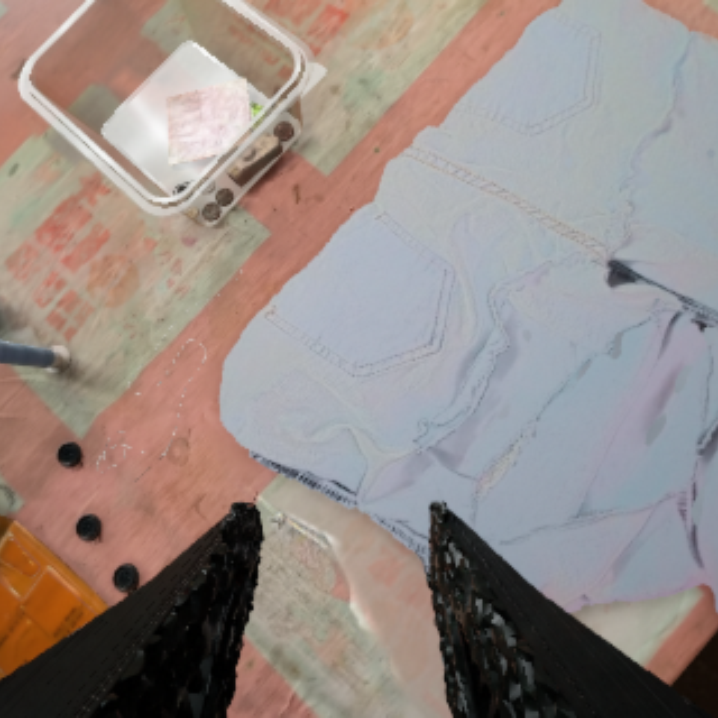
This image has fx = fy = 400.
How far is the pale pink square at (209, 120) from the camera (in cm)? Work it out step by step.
Physical span ≈ 7.7 cm
Endpoints: (168, 131), (250, 111)
Span in the image = sqrt((250 - 168)^2 + (131 - 111)^2) = 84 px
Distance from the camera = focal length * physical span / span in the image = 400 * 7.7 / 84 = 36.7 cm
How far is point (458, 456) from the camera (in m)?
0.280
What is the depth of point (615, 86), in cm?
31.1
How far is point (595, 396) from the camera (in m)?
0.276
